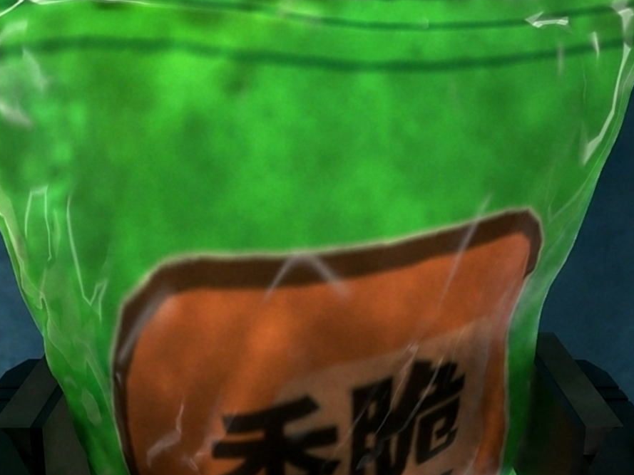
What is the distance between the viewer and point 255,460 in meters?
0.104

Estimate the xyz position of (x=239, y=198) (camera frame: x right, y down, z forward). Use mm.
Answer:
(-9, -5, 107)

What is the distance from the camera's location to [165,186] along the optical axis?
0.107 metres

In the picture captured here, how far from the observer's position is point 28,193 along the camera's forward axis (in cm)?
11.0

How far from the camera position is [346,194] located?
0.350 ft

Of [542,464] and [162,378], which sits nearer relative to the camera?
[162,378]

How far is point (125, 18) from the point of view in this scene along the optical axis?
0.109 meters

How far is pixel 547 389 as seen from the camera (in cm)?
12.6

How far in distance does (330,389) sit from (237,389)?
1.1 cm

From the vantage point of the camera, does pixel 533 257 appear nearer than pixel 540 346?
Yes

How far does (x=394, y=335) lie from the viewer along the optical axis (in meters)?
0.106

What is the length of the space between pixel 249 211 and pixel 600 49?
1.91 inches

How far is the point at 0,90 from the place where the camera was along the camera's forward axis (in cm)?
11.2

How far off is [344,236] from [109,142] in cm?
3.1

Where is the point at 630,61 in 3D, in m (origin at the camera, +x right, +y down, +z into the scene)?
(0.039, -0.022, 0.110)

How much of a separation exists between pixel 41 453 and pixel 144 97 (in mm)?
48

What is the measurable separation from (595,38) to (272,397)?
6.0cm

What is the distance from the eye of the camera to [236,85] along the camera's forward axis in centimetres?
10.9

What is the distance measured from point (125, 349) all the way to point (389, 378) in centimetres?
3.2

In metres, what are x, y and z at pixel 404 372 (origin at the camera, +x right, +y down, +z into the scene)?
(0.011, 0.016, 0.106)
